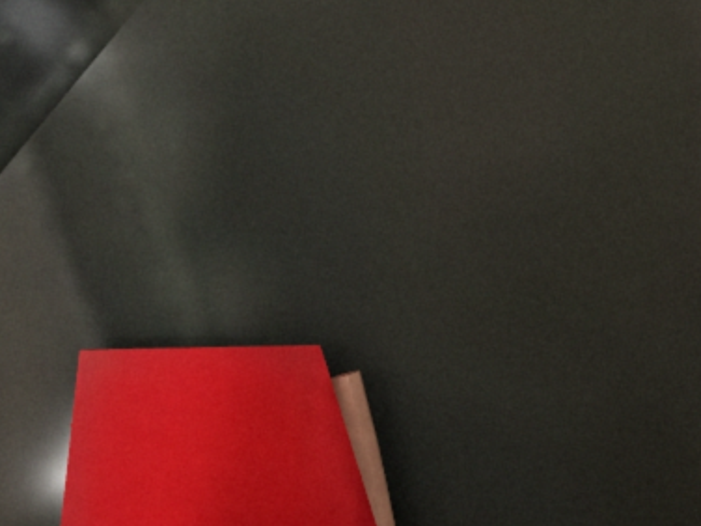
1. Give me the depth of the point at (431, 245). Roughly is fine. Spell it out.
nine centimetres
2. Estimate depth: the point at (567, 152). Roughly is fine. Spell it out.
ten centimetres
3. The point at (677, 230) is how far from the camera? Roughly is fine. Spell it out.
ten centimetres
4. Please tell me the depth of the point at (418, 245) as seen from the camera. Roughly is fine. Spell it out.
nine centimetres
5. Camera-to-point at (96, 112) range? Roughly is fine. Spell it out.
nine centimetres
